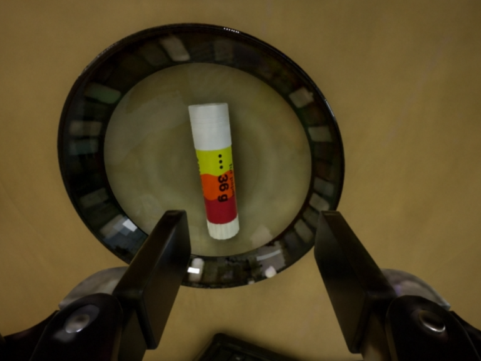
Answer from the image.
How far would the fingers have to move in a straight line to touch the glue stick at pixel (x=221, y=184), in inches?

approx. 3.5 in

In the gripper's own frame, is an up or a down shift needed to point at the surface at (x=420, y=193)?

down

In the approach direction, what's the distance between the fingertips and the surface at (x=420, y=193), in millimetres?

approx. 130 mm

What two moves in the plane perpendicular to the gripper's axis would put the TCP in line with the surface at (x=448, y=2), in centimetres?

right: 14.9 cm and up: 10.9 cm

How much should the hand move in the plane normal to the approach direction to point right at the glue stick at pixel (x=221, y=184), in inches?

left: 0.9 in and down: 0.8 in

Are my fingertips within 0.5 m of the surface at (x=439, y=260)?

yes

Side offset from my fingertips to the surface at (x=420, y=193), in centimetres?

right: 17.8 cm

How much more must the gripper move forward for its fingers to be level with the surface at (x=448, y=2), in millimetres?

approx. 130 mm

